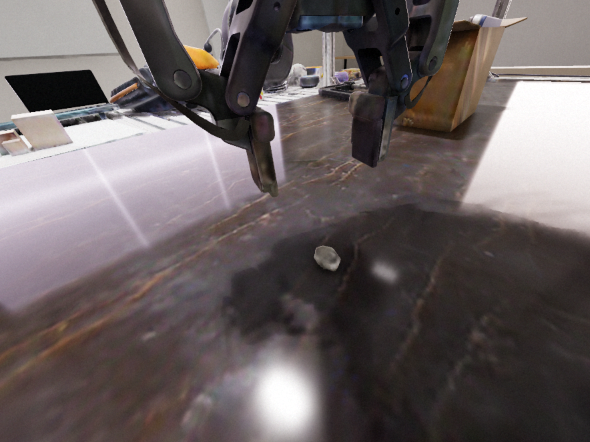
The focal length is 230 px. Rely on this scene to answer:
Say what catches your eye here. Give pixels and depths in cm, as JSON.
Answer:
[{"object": "larger wooden block", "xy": [37, 127], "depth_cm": 39.5}, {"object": "computer keyboard", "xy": [90, 110], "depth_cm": 56.3}]

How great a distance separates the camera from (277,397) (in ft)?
0.274

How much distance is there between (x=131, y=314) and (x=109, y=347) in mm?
16

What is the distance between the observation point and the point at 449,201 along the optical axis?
0.178 meters

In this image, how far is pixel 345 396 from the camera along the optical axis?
3.21 inches

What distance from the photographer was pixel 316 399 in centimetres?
8.2

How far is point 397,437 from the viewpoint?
2.79 inches

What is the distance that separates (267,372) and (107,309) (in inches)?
3.75

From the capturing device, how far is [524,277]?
0.114 meters

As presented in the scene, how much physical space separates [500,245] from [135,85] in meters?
0.733

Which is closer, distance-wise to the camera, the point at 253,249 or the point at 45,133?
the point at 253,249

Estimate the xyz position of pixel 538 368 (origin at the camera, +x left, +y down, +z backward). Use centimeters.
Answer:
(-9.6, 5.8, -8.1)

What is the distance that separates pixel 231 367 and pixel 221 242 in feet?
0.278

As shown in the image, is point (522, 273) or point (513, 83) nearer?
point (522, 273)

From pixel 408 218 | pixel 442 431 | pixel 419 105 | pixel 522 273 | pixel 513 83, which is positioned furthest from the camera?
pixel 513 83

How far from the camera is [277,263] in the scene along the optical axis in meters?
0.140

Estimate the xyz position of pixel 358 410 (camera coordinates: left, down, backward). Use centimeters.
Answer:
(-2.3, 6.8, -7.8)

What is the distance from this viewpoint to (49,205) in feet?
0.756
